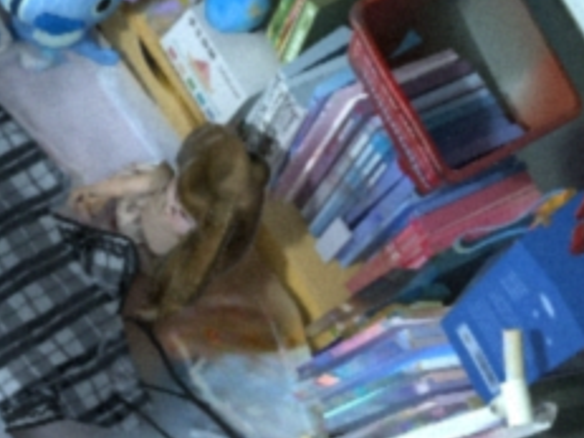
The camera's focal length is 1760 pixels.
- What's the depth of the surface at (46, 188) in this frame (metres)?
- Measured from the camera, the surface at (46, 188) is 2.0 meters away.
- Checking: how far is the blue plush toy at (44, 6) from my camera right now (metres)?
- The photo places the blue plush toy at (44, 6) at a depth of 1.9 meters.
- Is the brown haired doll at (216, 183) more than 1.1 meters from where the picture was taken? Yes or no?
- yes
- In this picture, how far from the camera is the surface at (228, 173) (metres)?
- From where the picture was taken, the surface at (228, 173) is about 1.8 meters away.
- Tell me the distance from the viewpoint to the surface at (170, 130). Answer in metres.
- The range from the camera to the surface at (170, 130) is 2.0 meters.
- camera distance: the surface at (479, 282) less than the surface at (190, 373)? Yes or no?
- yes
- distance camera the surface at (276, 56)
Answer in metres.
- The surface at (276, 56) appears at a camera distance of 1.9 meters.
